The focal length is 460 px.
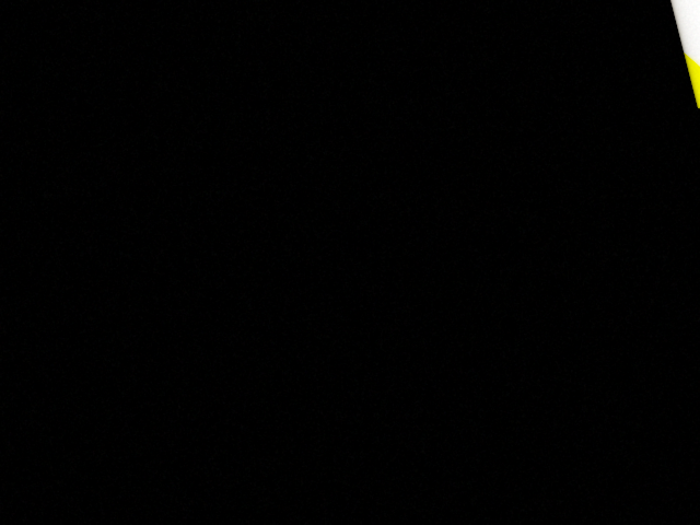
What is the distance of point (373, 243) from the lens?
3.922ft

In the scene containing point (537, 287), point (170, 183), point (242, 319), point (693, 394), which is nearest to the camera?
point (170, 183)

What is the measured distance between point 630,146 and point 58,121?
144.6 centimetres

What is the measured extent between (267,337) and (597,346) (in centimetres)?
94.9

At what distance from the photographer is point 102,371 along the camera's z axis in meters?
1.16

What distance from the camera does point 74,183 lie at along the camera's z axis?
1.08 meters

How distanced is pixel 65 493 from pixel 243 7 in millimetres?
1306

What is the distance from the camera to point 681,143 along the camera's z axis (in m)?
1.26

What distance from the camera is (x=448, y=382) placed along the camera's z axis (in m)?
1.29

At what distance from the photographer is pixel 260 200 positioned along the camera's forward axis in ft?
3.74

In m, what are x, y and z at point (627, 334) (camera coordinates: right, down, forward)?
(0.812, 0.210, 1.339)

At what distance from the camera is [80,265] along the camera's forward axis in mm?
1110

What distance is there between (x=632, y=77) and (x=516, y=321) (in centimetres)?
71.7

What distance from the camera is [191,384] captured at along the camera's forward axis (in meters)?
1.19

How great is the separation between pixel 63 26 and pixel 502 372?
4.572 ft

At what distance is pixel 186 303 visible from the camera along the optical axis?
115.8cm

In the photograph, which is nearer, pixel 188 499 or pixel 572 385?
pixel 188 499

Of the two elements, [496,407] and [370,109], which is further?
[496,407]

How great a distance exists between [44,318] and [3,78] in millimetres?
559

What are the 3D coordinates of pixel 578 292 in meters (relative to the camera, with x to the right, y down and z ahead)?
(0.646, 0.085, 1.296)

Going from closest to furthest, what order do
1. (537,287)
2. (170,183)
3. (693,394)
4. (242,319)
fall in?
(170,183), (242,319), (537,287), (693,394)

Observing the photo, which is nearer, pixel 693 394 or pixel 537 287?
pixel 537 287

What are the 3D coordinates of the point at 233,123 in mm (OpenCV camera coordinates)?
(-280, -336, 1102)
